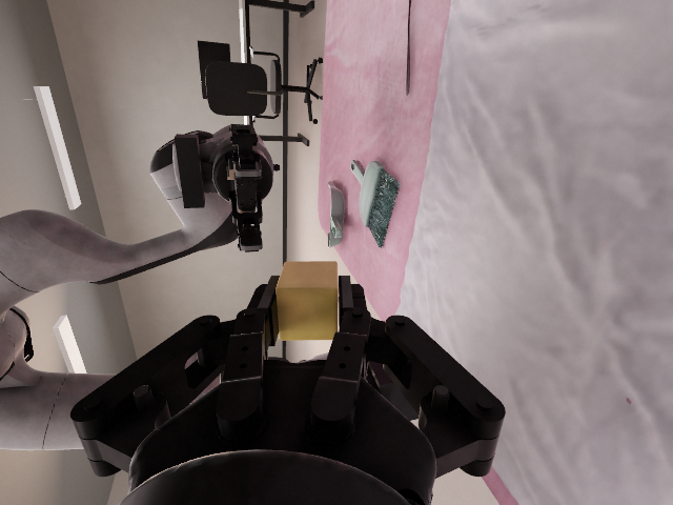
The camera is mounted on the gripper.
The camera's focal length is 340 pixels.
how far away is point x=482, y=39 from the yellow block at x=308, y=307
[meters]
0.305 m
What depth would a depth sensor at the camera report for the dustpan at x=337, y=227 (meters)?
0.677 m
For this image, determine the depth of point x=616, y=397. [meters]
0.223 m
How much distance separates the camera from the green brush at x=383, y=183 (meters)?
0.544 m
